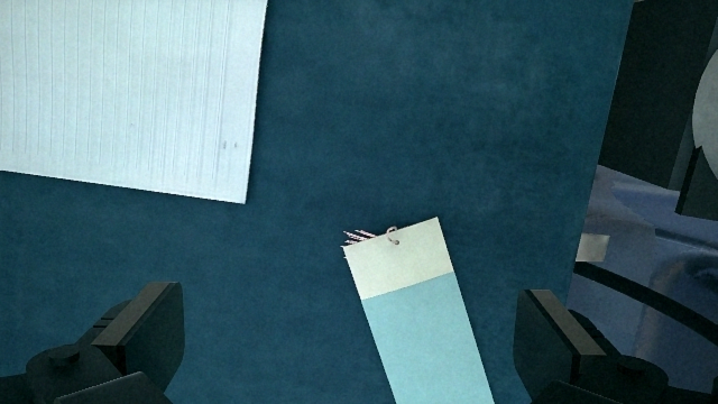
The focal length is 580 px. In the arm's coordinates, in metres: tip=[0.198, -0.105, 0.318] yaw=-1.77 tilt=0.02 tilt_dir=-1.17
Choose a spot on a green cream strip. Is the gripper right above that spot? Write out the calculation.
Green cream strip: pixel (414, 360)
Where the gripper would land: (347, 166)
Offset right in the picture ≈ 0.053 m
Offset up in the picture ≈ -0.141 m
Picture right, in the arm's axes = (cos(yaw), sin(yaw)) = (cos(-1.77), sin(-1.77)) = (-0.198, -0.980)
Picture up, in the arm's axes = (-sin(yaw), cos(yaw)) = (0.980, -0.198)
Move = offset right · picture right + offset up · picture up = 0.053 · (-0.198, -0.980) + (-0.141) · (0.980, -0.198) = (-0.149, -0.024) m
New position = tip + move = (0.198, -0.105) + (-0.149, -0.024) = (0.049, -0.129) m
Length of the move = √((-0.149)² + (-0.024)²) = 0.151 m
Lined up (within 0.02 m)? 0.151 ≥ 0.02, so no
